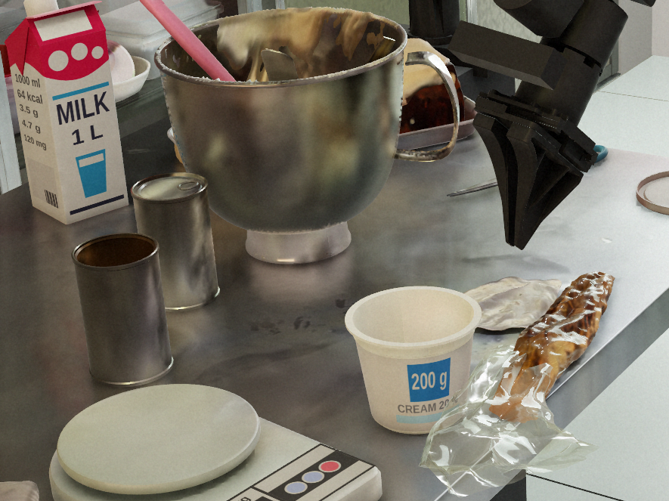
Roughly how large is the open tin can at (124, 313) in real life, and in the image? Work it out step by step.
Actual size ≈ 12.3 cm
Opposite edges: (112, 233), (136, 386)
Apparent size = √((136 - 112)² + (386 - 233)²) = 155 px
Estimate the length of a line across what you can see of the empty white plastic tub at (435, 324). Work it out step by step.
Actual size ≈ 8.3 cm
Opposite edges: (362, 374), (472, 342)
Apparent size = √((472 - 362)² + (374 - 342)²) = 115 px
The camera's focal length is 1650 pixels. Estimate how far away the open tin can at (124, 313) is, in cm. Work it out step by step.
Depth = focal length × actual size / apparent size = 1650 × 12.3 / 155 = 130.9 cm
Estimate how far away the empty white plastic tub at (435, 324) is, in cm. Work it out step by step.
Depth = focal length × actual size / apparent size = 1650 × 8.3 / 115 = 119.1 cm
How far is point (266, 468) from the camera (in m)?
1.12
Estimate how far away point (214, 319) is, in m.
1.40
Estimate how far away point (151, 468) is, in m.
1.10
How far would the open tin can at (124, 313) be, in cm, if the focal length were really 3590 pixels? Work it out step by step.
Depth = focal length × actual size / apparent size = 3590 × 12.3 / 155 = 284.9 cm
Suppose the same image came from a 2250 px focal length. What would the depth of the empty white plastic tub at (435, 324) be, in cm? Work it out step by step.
Depth = focal length × actual size / apparent size = 2250 × 8.3 / 115 = 162.4 cm
